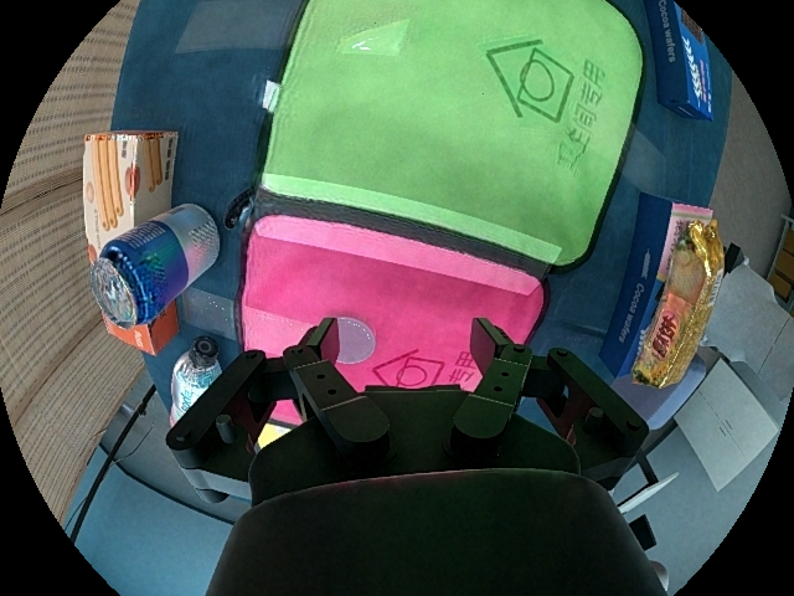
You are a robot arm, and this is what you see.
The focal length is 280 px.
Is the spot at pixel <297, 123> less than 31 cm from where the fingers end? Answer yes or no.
Yes
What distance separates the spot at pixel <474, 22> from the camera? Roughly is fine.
About 13 cm
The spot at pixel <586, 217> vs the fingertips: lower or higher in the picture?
Higher
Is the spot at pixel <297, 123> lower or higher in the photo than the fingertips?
Higher
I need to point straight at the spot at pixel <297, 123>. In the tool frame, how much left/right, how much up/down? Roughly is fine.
Left by 8 cm / up by 14 cm
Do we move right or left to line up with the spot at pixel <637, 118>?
Right
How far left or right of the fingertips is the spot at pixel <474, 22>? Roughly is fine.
Right by 5 cm
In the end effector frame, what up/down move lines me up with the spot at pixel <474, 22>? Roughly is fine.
Up by 22 cm
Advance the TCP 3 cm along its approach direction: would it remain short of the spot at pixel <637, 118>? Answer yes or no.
Yes
